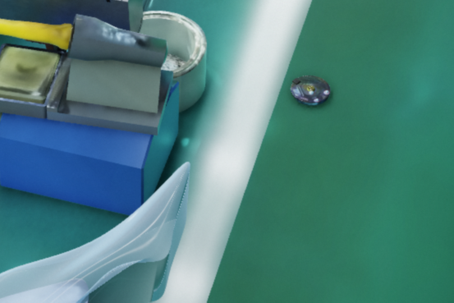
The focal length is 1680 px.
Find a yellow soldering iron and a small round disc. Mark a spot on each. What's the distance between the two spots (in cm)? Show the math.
Yellow soldering iron: at (12, 28), depth ≈ 151.7 cm
Small round disc: at (306, 89), depth ≈ 170.1 cm
Gap in the image plane ≈ 28.3 cm
Depth gap = 170.1 - 151.7 = 18.4 cm
Straight-line distance = √(gap in the image plane² + depth gap²) = √(28.3² + 18.4²) = 33.8 cm
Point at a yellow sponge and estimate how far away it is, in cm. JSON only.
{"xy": [11, 83], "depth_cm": 155.3}
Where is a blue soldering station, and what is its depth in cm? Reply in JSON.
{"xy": [77, 170], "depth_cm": 155.3}
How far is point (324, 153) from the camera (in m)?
1.644
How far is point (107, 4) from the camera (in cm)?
156.0
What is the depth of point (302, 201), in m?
1.599
